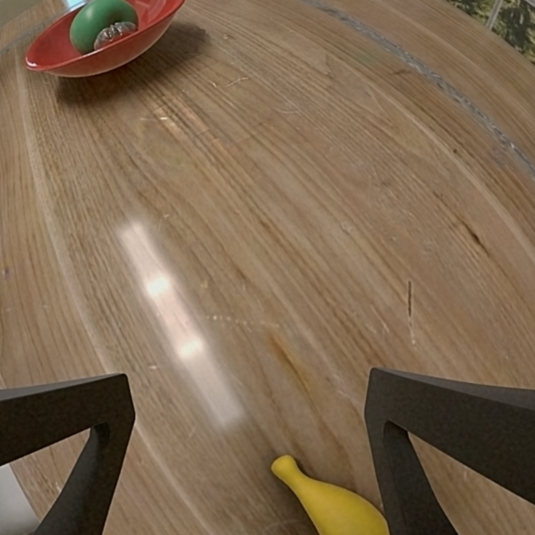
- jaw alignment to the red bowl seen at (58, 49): left by 21.4 centimetres and up by 23.9 centimetres
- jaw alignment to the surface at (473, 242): right by 14.4 centimetres and up by 3.1 centimetres
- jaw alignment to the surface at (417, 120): right by 12.5 centimetres and up by 12.7 centimetres
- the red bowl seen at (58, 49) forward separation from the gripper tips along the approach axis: 20.7 centimetres
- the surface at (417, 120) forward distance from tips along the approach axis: 18.1 centimetres
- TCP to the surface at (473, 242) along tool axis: 12.4 centimetres
